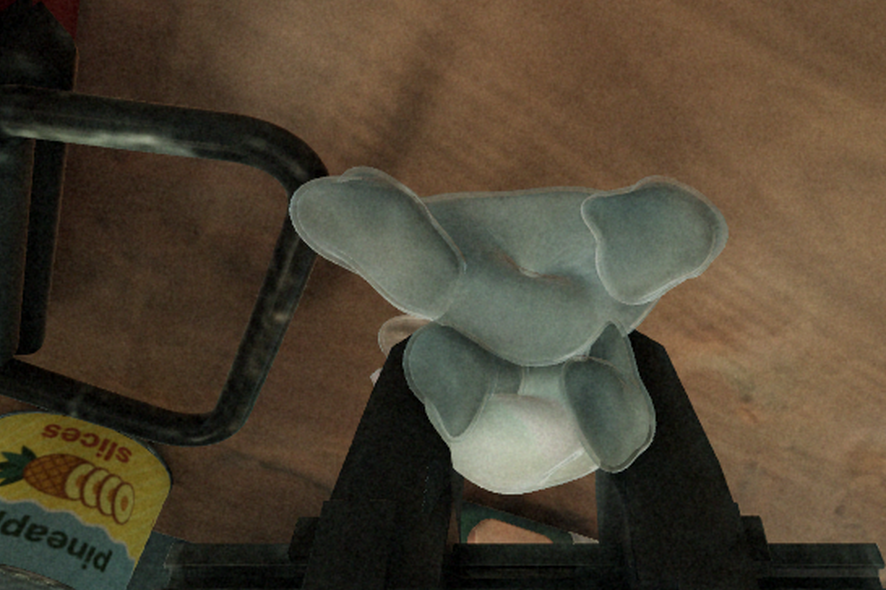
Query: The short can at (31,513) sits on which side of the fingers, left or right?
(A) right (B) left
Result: B
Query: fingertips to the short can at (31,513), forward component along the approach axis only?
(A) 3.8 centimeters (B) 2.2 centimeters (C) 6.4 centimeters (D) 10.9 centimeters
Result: B
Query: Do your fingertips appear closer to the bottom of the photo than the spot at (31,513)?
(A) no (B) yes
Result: A
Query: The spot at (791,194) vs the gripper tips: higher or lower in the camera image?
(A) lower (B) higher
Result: B
